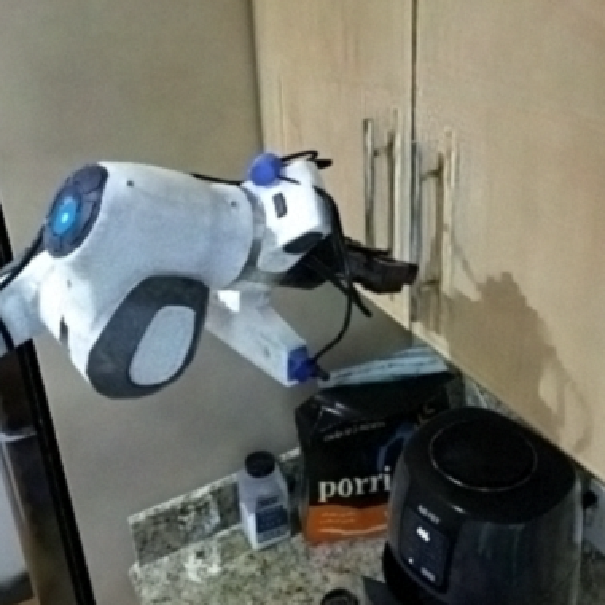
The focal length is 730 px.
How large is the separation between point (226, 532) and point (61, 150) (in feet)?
2.543

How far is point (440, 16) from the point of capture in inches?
25.90

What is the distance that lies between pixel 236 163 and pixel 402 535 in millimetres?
608

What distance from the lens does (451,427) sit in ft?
3.617

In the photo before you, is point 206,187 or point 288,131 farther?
point 288,131

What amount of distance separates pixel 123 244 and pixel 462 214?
352 mm

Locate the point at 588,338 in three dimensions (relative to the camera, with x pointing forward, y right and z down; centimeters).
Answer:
(60.3, 24.4, 3.1)

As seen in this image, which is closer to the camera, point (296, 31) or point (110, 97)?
point (296, 31)

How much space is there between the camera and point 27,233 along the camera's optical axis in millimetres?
1031

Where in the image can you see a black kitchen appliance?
[473,494]

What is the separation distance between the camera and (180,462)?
132.4 centimetres

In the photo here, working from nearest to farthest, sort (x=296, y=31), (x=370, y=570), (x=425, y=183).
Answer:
1. (x=425, y=183)
2. (x=296, y=31)
3. (x=370, y=570)

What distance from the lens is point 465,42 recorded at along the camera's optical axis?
2.086ft

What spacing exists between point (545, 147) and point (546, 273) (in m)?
0.113

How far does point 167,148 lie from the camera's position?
3.498ft

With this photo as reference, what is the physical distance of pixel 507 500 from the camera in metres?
0.986

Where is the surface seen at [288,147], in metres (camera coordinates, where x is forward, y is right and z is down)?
(1.045, -0.019, -0.226)

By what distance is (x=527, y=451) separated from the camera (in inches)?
41.14
